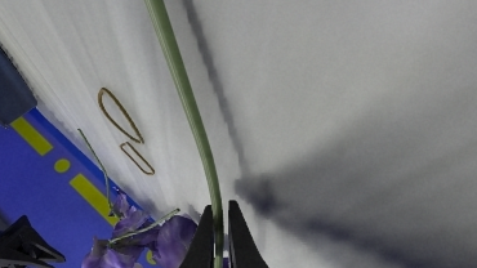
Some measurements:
The distance between the camera and the point at (3, 90) comes out to 14 in.
Taken left-right from the claw, the point at (3, 90) is located 11 in to the left.
